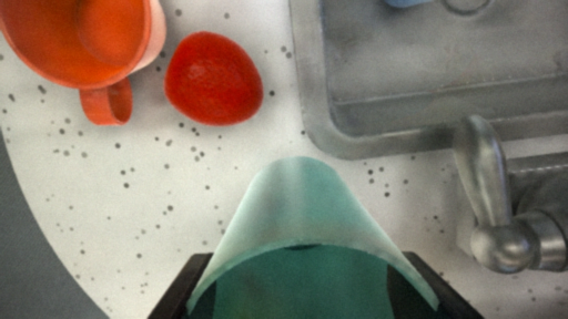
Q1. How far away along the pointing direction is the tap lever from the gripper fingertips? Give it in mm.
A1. Around 63 millimetres forward.

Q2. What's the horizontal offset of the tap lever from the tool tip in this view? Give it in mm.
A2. 89 millimetres to the right.

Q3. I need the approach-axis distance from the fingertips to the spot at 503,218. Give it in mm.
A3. The spot at 503,218 is 65 millimetres ahead.

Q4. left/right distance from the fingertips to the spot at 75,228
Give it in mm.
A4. Approximately 127 millimetres to the left.

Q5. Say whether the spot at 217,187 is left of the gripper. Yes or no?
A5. yes

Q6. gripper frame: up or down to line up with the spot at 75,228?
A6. You'd move down.

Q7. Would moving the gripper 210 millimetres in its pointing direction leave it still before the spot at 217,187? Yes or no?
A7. no

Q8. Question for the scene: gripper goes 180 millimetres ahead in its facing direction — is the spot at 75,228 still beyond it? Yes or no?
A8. no

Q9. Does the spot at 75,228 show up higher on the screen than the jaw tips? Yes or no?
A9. Yes.

